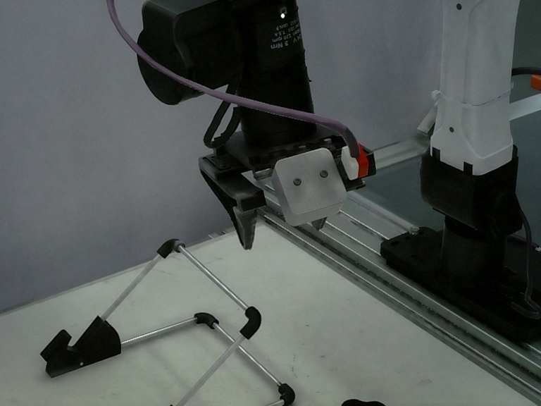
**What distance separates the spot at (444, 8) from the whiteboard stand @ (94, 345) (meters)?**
0.43

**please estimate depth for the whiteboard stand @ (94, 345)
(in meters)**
1.07

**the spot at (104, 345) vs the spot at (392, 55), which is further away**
spot at (392, 55)

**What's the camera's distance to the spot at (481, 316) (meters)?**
1.15

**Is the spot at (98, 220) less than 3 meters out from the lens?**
yep

